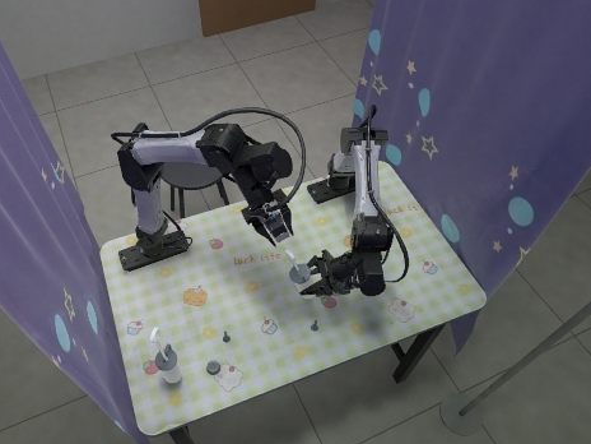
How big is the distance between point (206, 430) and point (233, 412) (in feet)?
0.40

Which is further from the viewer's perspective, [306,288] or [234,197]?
[234,197]

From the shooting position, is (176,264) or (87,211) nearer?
(176,264)

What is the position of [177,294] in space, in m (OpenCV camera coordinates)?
(-0.333, 0.203, 1.316)

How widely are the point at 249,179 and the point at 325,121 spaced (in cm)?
201.1

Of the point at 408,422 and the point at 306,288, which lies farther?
the point at 408,422

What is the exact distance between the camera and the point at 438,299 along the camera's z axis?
1.35 metres

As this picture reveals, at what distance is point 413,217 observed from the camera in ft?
5.00

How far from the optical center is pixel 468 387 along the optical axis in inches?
77.13

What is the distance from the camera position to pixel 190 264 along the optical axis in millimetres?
1376

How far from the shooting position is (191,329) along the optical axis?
1255 mm

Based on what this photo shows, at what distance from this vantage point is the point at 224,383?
1.18 meters

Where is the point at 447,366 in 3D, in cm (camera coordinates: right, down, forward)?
(62.9, 60.1, 200.6)

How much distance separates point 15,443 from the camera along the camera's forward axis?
1.72 meters

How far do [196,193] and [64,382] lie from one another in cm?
110.5

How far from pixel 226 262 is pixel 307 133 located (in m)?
1.58

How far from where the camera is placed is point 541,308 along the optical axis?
7.208ft

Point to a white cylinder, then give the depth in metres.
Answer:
(162, 362), 1.048 metres
